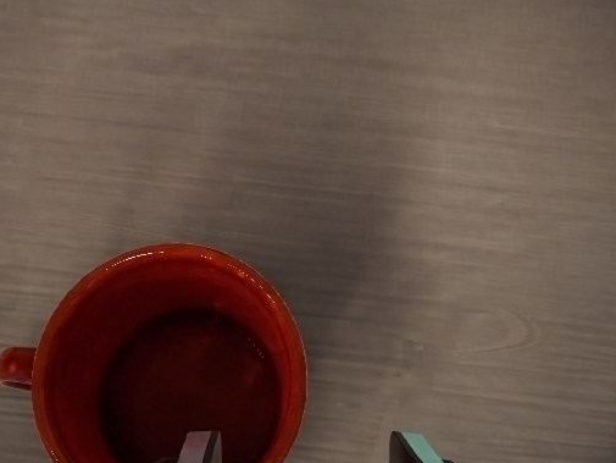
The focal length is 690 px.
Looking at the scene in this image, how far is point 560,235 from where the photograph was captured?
0.337 meters

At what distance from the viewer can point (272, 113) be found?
34.9 cm

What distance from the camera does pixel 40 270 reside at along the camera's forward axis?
1.028ft

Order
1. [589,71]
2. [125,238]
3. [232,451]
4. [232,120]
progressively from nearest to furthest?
[232,451]
[125,238]
[232,120]
[589,71]

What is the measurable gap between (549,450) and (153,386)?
17.2cm

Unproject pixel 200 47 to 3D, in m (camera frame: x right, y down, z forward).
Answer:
(-0.057, -0.097, 0.359)

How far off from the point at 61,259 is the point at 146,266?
0.311 feet

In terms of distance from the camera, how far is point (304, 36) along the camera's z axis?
36.5 cm

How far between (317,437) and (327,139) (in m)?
0.142

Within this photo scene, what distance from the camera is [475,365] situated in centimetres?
31.3

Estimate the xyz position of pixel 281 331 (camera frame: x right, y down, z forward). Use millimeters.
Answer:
(-9, 34, 235)

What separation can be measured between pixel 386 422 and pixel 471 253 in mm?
88

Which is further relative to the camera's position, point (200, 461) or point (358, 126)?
point (358, 126)

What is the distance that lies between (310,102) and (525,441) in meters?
0.187

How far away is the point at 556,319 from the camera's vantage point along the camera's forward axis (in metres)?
0.323

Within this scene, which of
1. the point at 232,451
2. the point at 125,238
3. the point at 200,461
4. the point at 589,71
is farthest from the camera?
the point at 589,71

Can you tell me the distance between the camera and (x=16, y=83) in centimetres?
34.5

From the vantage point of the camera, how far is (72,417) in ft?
0.802

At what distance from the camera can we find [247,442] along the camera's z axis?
0.293 m

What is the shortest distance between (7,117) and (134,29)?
0.081 meters

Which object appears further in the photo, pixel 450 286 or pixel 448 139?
pixel 448 139

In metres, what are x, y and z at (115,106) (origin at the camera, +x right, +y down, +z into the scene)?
(-0.098, -0.063, 0.344)

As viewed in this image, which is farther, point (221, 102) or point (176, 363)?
point (221, 102)
